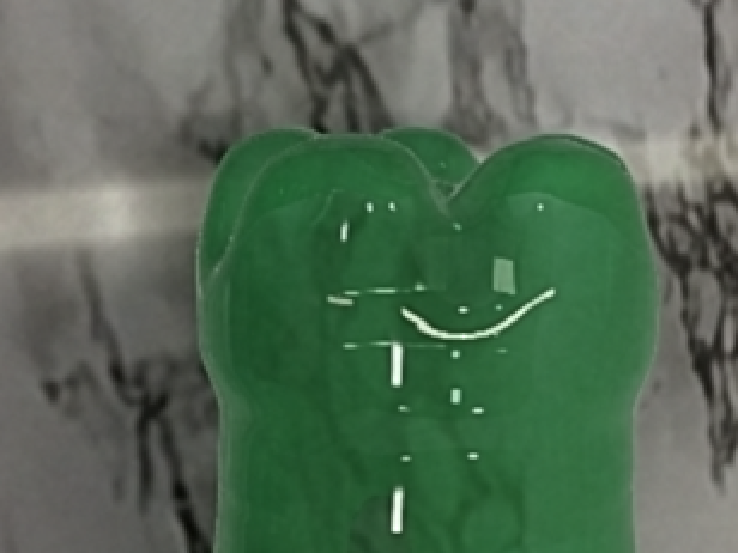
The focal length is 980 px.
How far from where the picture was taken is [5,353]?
15.5 centimetres

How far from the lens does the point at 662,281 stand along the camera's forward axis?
177 millimetres

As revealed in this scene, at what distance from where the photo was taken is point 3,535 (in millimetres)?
159

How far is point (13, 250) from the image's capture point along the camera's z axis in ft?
0.502

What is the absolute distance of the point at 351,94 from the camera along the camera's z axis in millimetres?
160

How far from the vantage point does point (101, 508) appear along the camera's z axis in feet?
0.530

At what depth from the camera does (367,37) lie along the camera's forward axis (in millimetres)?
159
